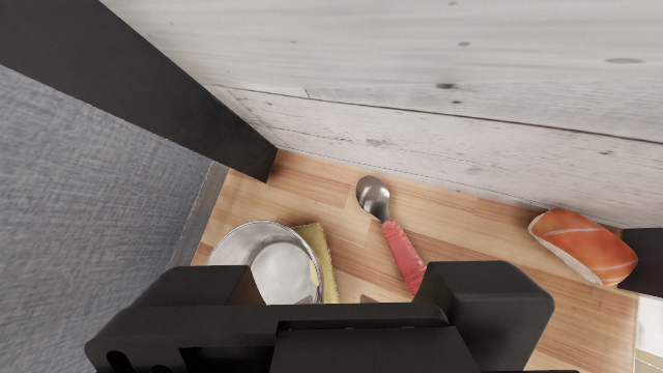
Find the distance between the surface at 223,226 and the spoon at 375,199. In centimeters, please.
19.0 cm
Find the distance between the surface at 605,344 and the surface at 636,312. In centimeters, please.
3.3 cm
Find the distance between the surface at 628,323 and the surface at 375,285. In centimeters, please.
18.3 cm
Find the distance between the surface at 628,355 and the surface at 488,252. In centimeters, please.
10.4 cm
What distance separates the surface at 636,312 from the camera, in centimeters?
15.4 cm
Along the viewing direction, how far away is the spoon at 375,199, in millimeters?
204 mm
